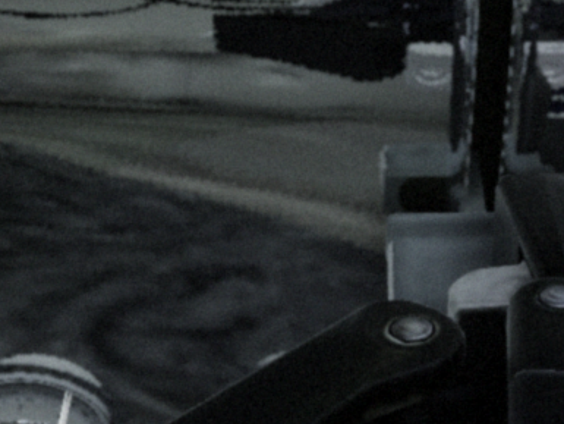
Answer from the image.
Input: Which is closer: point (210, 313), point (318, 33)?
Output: point (318, 33)
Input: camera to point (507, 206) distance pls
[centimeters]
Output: 15.5 centimeters
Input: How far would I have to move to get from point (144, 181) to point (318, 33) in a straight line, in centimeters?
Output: 4.1 centimeters
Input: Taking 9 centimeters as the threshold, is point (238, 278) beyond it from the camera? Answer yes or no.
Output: yes
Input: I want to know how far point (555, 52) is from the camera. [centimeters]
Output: 16.9 centimeters
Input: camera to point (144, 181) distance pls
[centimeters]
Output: 18.7 centimeters
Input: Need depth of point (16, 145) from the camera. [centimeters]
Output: 18.3 centimeters
